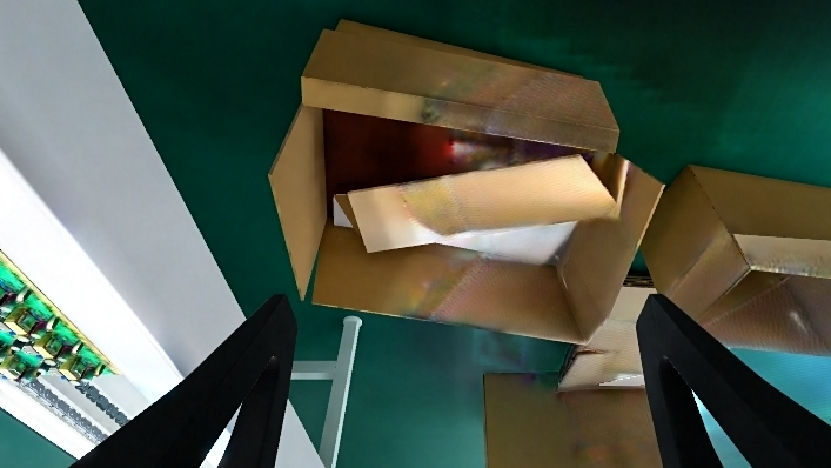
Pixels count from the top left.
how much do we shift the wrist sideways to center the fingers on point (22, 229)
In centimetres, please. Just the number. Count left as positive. +24.2
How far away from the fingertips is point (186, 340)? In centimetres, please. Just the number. 34.6
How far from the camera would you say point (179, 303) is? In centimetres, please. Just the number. 36.9
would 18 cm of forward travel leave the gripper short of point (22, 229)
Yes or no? no
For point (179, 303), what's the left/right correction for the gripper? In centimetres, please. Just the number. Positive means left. +21.9
